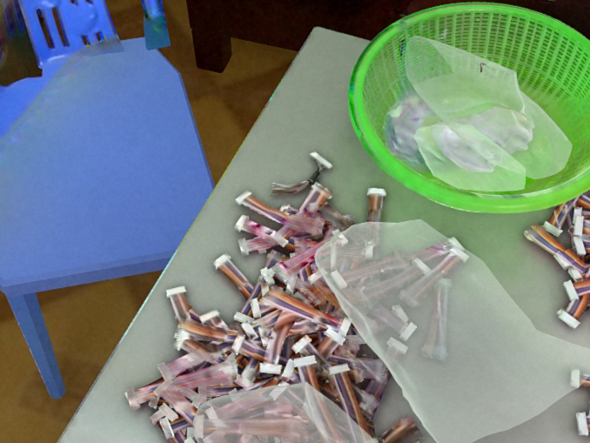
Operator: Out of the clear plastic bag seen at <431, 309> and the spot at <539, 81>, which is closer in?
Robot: It looks like the clear plastic bag seen at <431, 309> is nearer.
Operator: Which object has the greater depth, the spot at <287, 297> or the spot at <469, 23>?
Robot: The spot at <469, 23>, it's more distant.
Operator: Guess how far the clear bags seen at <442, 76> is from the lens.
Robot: Depth: 982 millimetres.
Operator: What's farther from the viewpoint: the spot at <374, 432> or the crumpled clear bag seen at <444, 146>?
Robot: The farther one is the crumpled clear bag seen at <444, 146>.
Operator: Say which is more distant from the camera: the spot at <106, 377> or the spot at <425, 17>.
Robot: The spot at <425, 17> is more distant.
